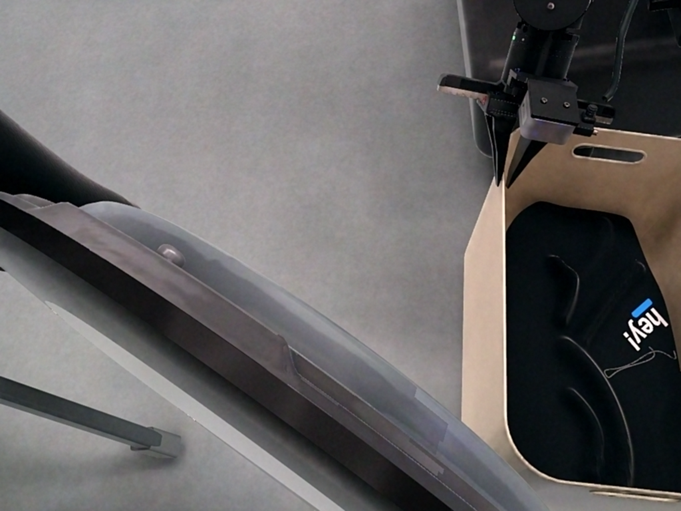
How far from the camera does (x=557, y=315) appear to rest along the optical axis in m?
0.83

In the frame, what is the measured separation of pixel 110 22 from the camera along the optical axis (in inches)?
54.11

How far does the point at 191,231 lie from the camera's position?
44.84 inches

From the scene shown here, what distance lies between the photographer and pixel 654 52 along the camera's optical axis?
0.85 meters

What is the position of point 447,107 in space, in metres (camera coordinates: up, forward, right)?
(0.223, 1.160, 0.162)

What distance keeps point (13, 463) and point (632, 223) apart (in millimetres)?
851

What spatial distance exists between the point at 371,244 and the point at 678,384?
1.421ft

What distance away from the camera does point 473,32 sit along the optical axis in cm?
90.9

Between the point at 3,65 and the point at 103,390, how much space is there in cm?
67.4

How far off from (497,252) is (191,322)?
51.1 cm

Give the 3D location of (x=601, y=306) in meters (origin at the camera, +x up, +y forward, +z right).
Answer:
(-0.056, 0.847, 0.287)

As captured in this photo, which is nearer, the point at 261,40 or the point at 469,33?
the point at 469,33

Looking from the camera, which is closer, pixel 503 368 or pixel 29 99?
pixel 503 368

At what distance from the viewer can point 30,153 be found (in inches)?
19.07

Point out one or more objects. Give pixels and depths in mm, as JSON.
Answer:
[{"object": "grey clothes rack", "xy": [56, 406], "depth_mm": 842}, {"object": "dryer door", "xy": [357, 424], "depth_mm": 289}]

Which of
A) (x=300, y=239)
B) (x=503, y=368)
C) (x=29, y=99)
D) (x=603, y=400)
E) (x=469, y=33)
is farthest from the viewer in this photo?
(x=29, y=99)

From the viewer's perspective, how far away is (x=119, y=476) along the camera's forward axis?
986mm

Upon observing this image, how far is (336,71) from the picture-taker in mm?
1231
